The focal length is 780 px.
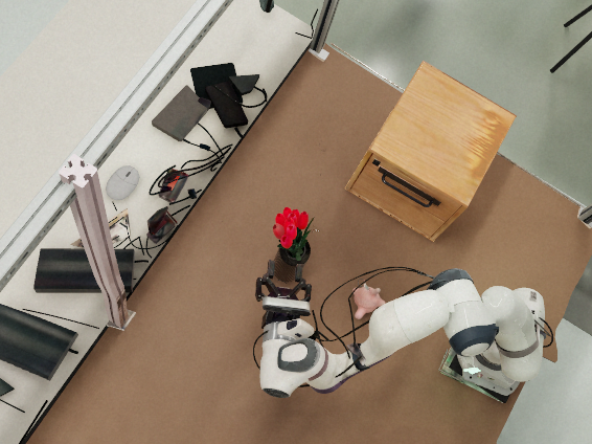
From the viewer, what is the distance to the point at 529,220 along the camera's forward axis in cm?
261.1

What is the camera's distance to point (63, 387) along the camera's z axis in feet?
7.29

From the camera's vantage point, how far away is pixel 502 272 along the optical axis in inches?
99.80

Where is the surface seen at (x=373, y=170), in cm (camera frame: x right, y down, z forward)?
(23.5, -15.6, 234.1)

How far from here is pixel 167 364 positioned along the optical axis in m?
2.29

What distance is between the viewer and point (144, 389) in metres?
2.25

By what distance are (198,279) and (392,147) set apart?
28.06 inches

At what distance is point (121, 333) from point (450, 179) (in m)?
1.06

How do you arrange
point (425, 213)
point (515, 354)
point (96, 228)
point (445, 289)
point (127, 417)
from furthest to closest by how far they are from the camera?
point (425, 213) → point (127, 417) → point (515, 354) → point (445, 289) → point (96, 228)

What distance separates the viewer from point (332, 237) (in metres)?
2.49

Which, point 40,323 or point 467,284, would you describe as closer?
point 467,284

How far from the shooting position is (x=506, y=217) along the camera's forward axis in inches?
102.47

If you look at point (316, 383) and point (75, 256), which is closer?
point (316, 383)

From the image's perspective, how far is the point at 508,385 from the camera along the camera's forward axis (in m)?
2.35

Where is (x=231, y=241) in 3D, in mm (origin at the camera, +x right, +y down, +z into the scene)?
(-202, 61, 2437)

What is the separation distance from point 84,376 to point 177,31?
1.26 meters

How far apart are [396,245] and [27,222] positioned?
59.64 inches
